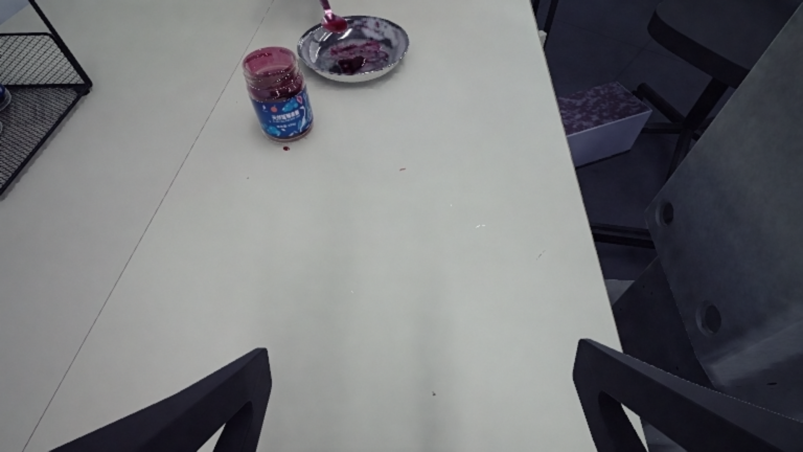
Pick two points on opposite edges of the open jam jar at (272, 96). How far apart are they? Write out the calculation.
Real span ~ 5.7 cm
Edges: (252, 103), (306, 85)
Span in pixels = sqrt((306 - 252)**2 + (103 - 85)**2) = 57 px
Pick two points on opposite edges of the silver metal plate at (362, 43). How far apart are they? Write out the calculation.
Real span ~ 14.2 cm
Edges: (296, 48), (408, 48)
Span in pixels = 408 - 296 = 112 px
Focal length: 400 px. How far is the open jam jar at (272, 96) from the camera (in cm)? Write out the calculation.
Depth = focal length * real span / span in pixels = 400 * 5.7 / 57 = 40.0 cm
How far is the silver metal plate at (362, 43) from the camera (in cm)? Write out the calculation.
Depth = focal length * real span / span in pixels = 400 * 14.2 / 112 = 50.7 cm
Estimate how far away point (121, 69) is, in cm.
52.5
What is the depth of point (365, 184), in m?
0.395
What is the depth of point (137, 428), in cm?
6.7
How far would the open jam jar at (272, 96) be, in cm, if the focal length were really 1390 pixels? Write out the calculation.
Depth = focal length * real span / span in pixels = 1390 * 5.7 / 57 = 139.0 cm
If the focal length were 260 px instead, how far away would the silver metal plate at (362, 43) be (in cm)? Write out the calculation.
Depth = focal length * real span / span in pixels = 260 * 14.2 / 112 = 33.0 cm
